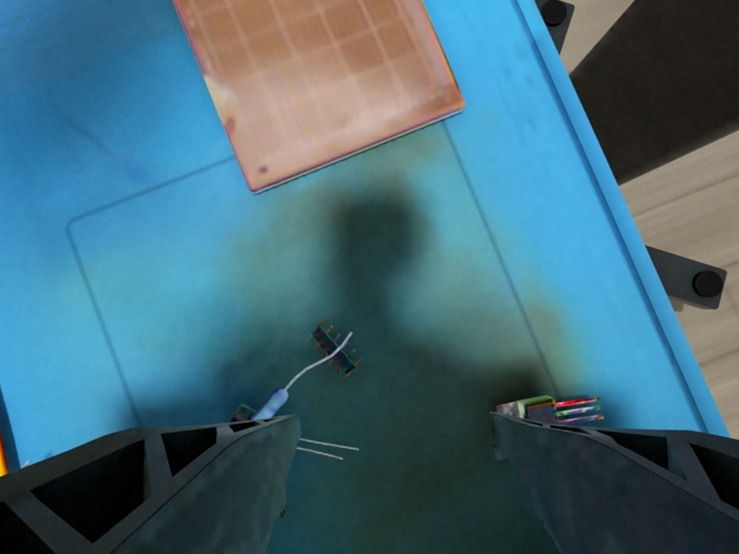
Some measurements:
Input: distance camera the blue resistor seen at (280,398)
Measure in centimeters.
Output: About 10.0 cm
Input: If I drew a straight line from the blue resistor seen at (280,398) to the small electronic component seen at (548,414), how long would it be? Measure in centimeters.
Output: About 7.4 cm
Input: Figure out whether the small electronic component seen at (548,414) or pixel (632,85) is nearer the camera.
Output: The small electronic component seen at (548,414)
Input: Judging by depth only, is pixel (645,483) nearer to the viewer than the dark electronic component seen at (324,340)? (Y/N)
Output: Y
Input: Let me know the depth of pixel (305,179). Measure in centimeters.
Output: About 11.6 cm
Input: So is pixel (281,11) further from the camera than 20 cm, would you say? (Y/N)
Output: N
